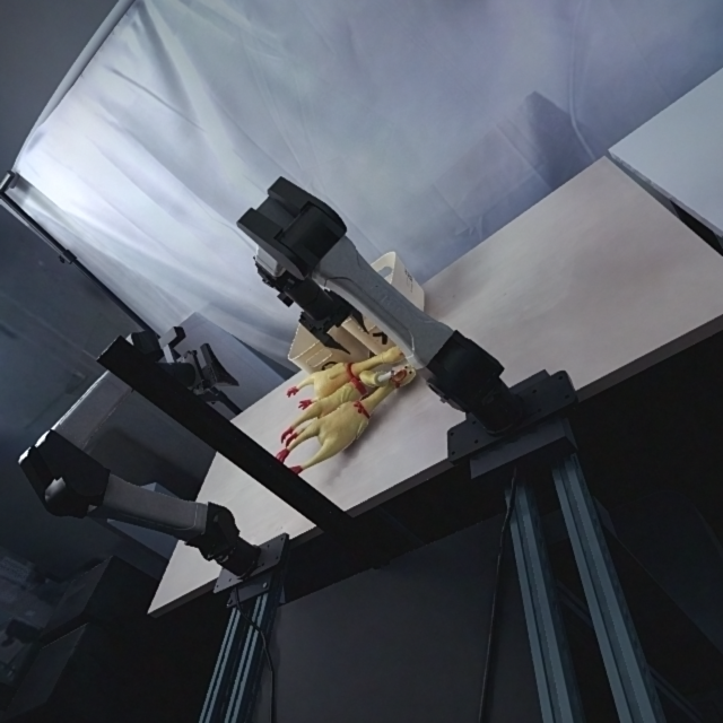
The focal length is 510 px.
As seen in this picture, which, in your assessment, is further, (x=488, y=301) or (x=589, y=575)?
(x=488, y=301)

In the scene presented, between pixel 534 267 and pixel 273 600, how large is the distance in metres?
0.85

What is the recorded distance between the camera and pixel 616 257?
36.23 inches

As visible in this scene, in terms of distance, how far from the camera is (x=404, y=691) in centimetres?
64.1

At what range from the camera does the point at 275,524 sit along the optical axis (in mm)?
1117

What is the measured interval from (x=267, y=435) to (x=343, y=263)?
930 millimetres

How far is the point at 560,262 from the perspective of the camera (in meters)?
1.03

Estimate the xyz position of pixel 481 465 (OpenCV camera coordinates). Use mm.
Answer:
(166, 145, 710)

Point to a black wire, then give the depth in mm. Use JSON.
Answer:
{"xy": [495, 594], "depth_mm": 634}

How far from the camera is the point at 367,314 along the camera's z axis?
697mm

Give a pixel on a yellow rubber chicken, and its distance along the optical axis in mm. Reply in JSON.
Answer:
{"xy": [348, 414], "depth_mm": 1094}

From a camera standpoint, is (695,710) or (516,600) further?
(695,710)

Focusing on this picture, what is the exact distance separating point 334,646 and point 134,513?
39.4 centimetres

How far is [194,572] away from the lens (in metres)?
1.23

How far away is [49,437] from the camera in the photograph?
0.79 meters

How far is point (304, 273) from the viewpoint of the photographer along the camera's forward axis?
0.68 m

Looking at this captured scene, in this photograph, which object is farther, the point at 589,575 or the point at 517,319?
the point at 517,319

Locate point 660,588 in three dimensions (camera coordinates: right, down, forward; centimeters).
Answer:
(39.8, 30.1, 68.3)

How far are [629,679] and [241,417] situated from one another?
4.799 feet
